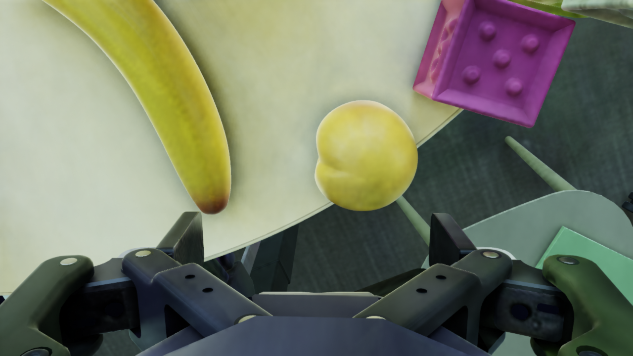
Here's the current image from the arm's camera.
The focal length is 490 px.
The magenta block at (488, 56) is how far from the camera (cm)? 24.2 centimetres
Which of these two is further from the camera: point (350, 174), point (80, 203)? point (80, 203)
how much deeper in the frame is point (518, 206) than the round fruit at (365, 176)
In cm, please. 73.6 centimetres
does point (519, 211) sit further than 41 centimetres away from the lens yes
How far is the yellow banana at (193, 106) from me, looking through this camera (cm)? 26.5 centimetres
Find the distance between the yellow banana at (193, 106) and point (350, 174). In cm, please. 9.3 centimetres
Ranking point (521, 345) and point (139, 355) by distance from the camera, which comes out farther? point (521, 345)
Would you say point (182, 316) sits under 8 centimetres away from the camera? no
